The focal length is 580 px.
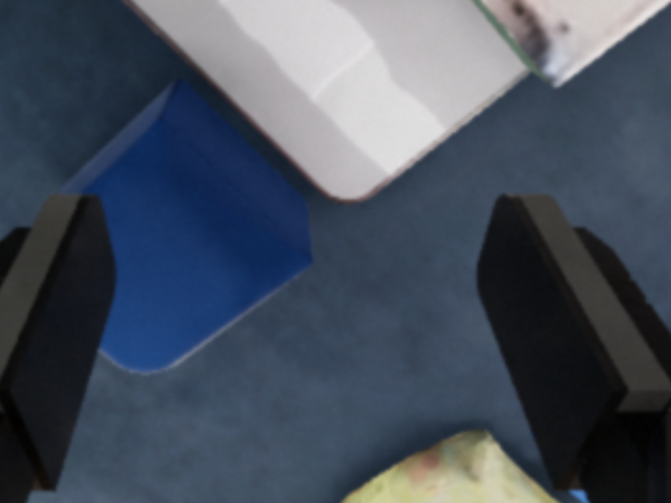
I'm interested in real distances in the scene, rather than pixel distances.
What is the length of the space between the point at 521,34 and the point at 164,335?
0.13 metres

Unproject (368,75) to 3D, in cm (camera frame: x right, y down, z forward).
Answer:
(0.9, -5.7, 18.0)

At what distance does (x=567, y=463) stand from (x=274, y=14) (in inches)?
5.46

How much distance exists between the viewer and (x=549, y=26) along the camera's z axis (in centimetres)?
15.6

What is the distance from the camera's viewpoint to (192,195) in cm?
14.6

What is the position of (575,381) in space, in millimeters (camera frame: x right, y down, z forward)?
(28, 15, 76)

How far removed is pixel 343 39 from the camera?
173mm

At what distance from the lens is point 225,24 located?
0.17 meters

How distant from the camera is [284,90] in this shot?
0.18m

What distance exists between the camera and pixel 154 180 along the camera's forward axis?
0.14 m

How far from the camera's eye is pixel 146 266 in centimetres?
14.9

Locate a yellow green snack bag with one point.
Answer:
(465, 501)

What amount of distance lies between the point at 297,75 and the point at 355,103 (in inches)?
0.83

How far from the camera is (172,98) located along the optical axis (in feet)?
0.53
